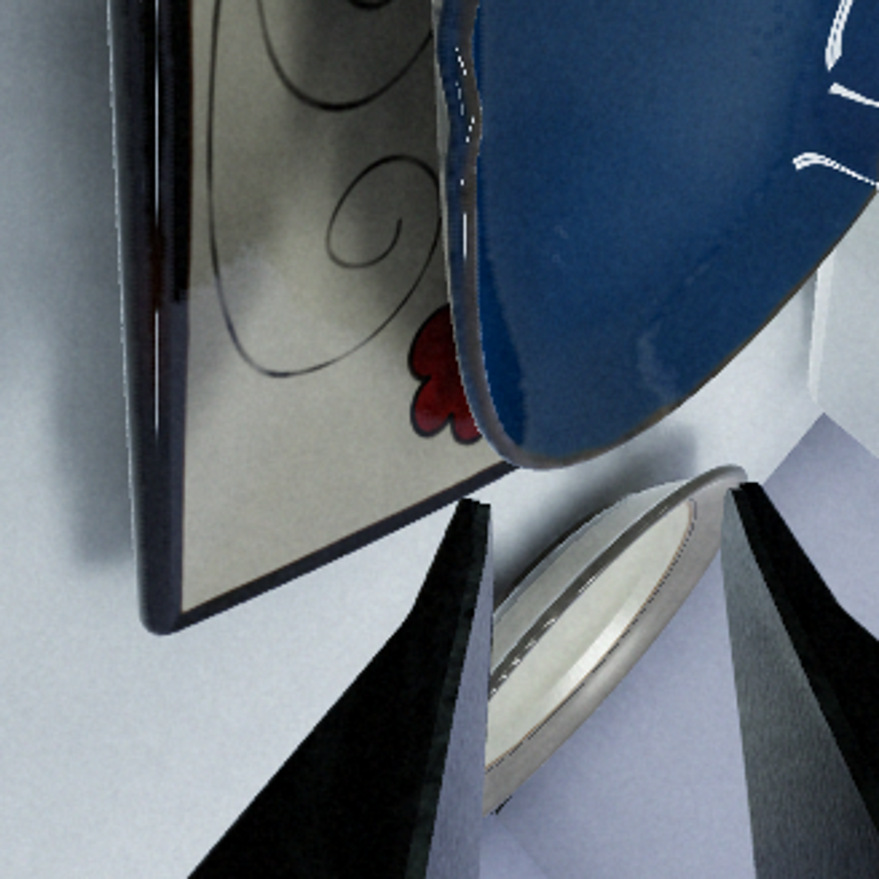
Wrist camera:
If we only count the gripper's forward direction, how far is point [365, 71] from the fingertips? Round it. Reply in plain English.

Measured along the approach axis, the fingertips are short of point [365, 71] by 0.03 metres.

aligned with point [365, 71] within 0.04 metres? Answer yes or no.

no

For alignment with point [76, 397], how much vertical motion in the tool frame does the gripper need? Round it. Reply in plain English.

To bring the jaws onto point [76, 397] vertically in the wrist view, the gripper should travel 0.02 metres up.

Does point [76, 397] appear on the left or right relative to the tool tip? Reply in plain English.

Aligning the TCP with point [76, 397] requires a shift to the left.

